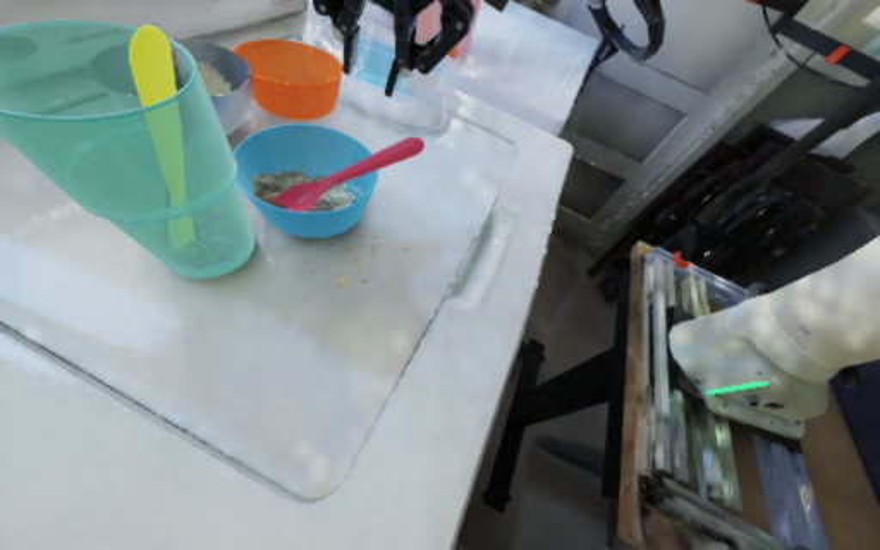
A gripper closing on the yellow utensil @ (157, 76) needs an opening of about 17 mm.
In this photo, of the green cup @ (160, 179) and the red utensil @ (389, 155), the one closer to the camera is the green cup.
